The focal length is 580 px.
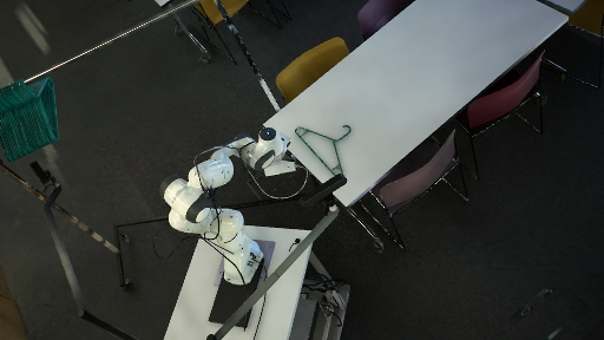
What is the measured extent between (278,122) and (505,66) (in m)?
1.202

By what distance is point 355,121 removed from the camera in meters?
3.002

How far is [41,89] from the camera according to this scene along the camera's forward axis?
8.965 ft

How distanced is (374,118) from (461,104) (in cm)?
43.7

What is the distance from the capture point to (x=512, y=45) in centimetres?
294.4

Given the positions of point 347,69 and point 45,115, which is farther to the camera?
point 347,69

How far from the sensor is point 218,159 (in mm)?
2202

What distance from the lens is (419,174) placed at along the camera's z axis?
9.001 ft

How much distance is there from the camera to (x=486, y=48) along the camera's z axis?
9.789 ft

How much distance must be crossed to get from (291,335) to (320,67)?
5.108ft

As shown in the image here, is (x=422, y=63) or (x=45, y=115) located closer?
(x=45, y=115)

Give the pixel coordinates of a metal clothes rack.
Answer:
(117, 234)

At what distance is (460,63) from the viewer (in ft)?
9.802

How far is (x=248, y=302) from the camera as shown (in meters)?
1.988

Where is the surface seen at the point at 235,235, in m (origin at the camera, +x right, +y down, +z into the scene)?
(-0.288, 0.283, 2.496)

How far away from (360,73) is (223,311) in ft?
4.768

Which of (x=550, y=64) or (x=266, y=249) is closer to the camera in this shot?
(x=266, y=249)

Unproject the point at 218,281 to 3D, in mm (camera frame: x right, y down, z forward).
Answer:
(-390, 523, 2712)
